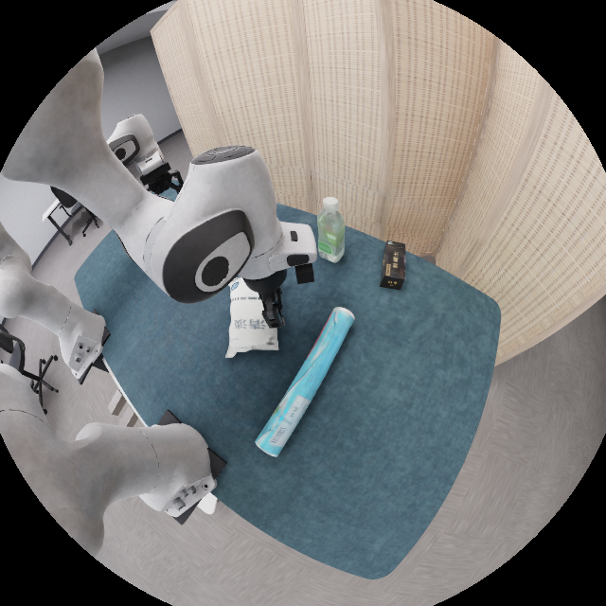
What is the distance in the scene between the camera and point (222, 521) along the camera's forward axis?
74.5 cm

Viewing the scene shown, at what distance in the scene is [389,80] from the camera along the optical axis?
0.499m

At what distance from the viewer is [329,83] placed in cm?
67.7

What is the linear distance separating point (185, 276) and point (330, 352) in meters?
0.282

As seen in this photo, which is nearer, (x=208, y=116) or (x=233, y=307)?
(x=233, y=307)

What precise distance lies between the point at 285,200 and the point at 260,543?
2.070m

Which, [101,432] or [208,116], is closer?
[101,432]

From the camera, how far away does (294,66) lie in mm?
661

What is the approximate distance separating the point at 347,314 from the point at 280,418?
8.64 inches

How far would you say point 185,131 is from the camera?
111.7 centimetres

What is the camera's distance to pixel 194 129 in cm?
103.8

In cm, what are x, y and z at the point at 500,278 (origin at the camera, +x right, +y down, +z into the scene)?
(80.1, -9.8, 67.3)

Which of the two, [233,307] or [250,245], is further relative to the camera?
[233,307]

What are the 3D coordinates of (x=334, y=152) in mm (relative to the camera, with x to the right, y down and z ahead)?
(166, -785, 1002)

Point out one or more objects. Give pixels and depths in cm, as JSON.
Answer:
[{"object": "clear bottle", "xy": [332, 249], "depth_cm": 50.0}, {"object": "black box", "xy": [398, 253], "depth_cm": 49.1}, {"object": "blue plastic wrap roll", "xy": [274, 430], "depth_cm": 32.9}]

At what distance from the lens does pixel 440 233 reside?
1.239 meters

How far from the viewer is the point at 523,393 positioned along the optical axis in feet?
2.880

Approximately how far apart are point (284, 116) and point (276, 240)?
110.8cm
